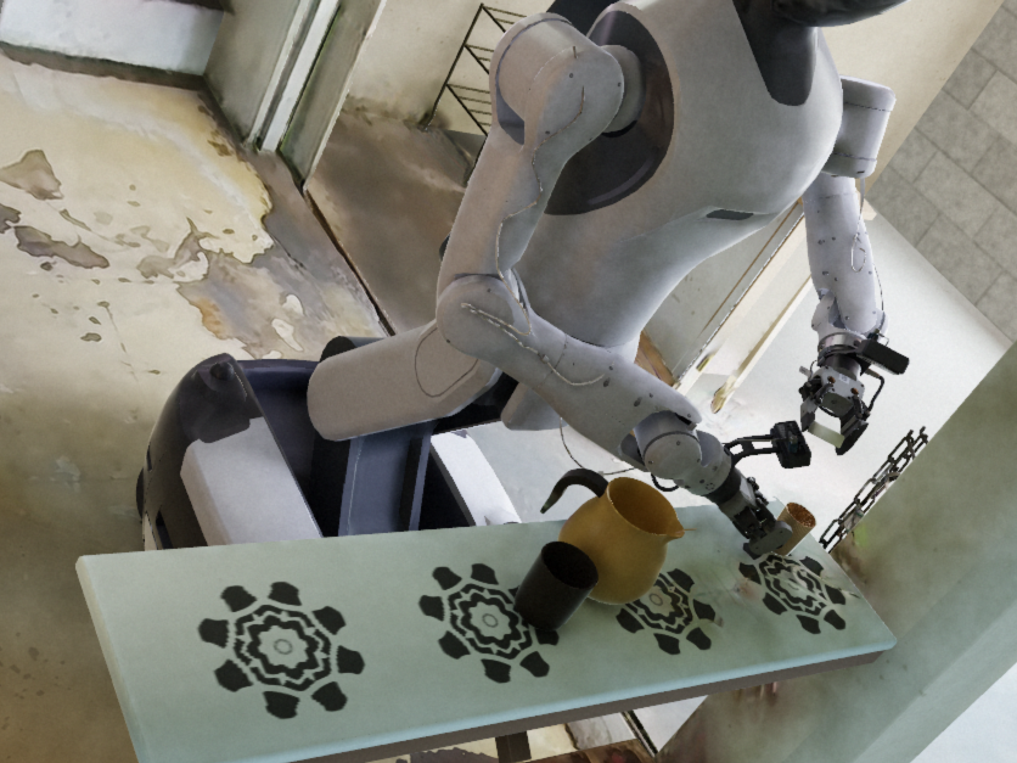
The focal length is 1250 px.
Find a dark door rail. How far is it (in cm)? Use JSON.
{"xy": [387, 321], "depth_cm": 323.9}
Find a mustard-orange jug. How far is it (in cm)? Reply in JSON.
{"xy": [603, 528], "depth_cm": 146.6}
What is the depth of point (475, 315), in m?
1.467
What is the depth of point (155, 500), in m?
2.105
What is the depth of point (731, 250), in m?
3.013
